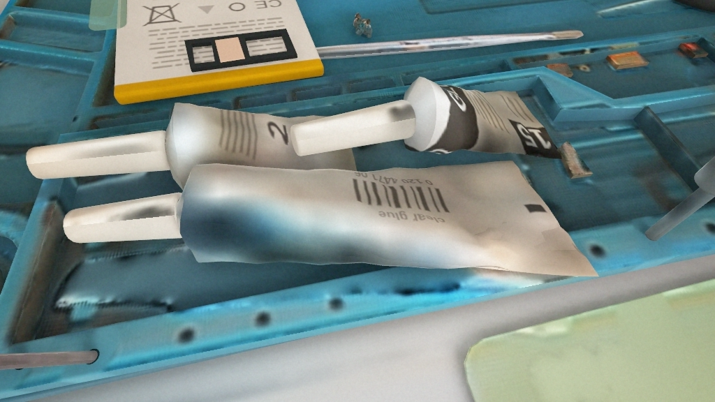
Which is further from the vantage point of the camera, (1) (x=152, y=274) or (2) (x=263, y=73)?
(2) (x=263, y=73)

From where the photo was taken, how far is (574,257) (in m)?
0.071

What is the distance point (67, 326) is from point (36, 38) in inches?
5.20

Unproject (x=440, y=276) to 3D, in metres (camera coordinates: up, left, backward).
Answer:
(-0.016, -0.018, -0.072)

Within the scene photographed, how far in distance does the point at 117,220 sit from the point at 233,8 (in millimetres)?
100

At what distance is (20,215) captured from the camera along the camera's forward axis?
86 mm

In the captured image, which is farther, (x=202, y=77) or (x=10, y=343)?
(x=202, y=77)

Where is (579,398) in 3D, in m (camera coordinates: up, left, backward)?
(-0.040, -0.045, -0.068)

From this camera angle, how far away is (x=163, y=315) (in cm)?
6.8

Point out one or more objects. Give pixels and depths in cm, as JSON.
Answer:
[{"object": "large white glue tube", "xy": [369, 222], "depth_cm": 7.0}, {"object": "grey screwdriver", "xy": [702, 194], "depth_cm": 6.5}]

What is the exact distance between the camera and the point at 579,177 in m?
0.093

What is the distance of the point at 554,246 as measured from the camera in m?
0.073

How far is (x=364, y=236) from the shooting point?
68 millimetres

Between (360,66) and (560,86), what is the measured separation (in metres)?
0.068

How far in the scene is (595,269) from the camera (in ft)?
0.240

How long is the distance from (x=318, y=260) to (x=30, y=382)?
0.057 metres

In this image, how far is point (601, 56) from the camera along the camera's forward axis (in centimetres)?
12.6

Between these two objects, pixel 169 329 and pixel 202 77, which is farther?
pixel 202 77
